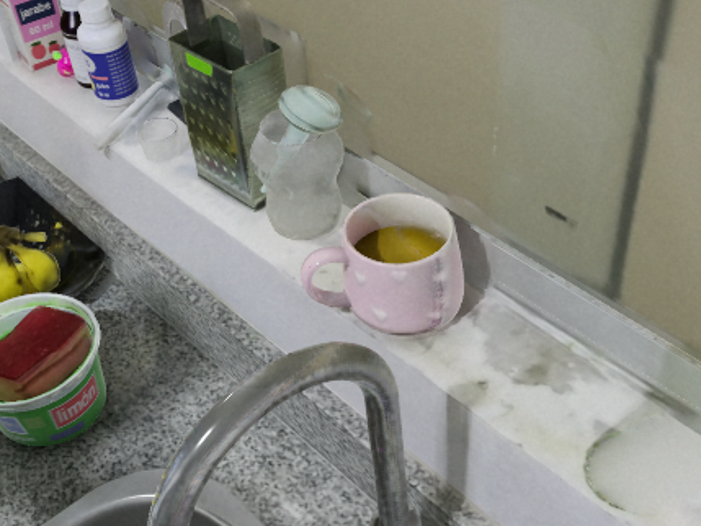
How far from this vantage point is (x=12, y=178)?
121.4 centimetres

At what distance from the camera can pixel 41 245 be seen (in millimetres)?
1165

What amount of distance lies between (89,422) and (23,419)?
0.241ft

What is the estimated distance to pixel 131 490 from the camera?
0.914 meters

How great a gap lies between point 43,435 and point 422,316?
0.429 m

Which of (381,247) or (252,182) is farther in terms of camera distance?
(252,182)

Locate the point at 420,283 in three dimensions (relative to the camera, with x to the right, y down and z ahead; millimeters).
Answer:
(54, 16, 722)

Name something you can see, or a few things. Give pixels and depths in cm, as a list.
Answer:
- steel box grater (216, 115): 84.5 cm

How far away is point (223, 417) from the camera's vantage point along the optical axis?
523 mm

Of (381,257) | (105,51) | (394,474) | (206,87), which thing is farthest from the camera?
(105,51)

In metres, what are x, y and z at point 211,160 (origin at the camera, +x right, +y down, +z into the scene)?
(-0.130, -0.096, 0.898)

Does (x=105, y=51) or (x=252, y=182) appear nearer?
(x=252, y=182)

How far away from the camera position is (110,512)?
908mm

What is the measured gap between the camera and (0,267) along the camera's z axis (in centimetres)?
99.8

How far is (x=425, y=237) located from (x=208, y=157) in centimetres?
23.9

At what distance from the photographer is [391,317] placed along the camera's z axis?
0.745 meters

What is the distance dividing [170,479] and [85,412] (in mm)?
462

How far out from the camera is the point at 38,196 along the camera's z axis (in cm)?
118.8
